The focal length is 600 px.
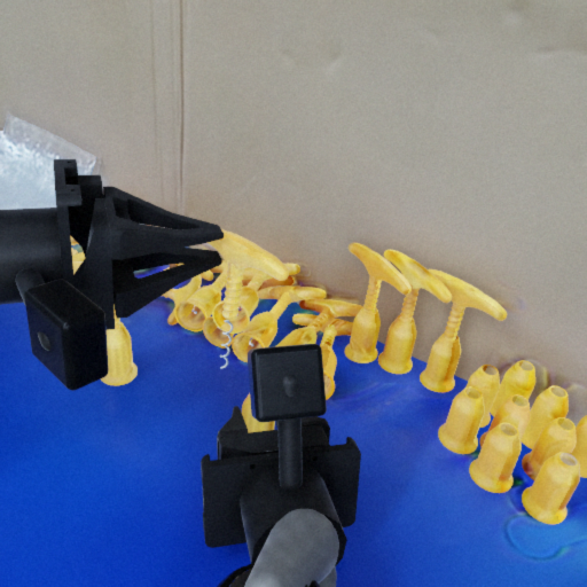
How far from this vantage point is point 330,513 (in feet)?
1.145

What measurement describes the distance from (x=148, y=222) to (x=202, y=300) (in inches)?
8.15

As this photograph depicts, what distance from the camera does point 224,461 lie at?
37.1cm

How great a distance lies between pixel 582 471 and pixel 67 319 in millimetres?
426

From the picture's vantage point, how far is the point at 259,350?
34.3 cm

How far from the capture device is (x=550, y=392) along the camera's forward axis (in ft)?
1.624

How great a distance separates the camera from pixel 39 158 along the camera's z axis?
79.8 cm

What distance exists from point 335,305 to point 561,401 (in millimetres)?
226

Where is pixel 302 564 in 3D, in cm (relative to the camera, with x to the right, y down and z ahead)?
(0.4, 13.3, 29.5)

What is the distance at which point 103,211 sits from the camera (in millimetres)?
360

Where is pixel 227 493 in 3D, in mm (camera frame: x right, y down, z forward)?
(-41, 125, 376)

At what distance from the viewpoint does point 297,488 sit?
355mm

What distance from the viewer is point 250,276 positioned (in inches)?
25.27

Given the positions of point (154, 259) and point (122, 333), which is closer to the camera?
point (154, 259)

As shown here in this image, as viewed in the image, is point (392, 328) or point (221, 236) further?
point (392, 328)

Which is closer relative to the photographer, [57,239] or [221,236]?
[57,239]

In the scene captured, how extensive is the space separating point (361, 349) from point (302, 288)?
0.317 feet
